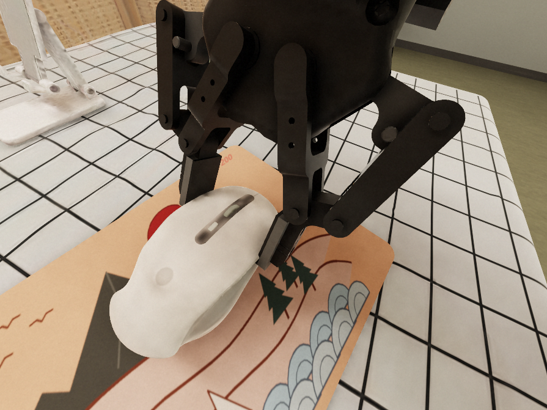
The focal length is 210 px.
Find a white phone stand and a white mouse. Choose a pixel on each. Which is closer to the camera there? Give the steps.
White phone stand: at (76, 102), depth ≈ 26.8 cm
White mouse: at (196, 245), depth ≈ 10.4 cm
Depths: 10.4 < 26.8
Closer: white mouse
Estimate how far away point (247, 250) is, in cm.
10.9
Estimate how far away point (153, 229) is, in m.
0.179
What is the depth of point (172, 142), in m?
0.247
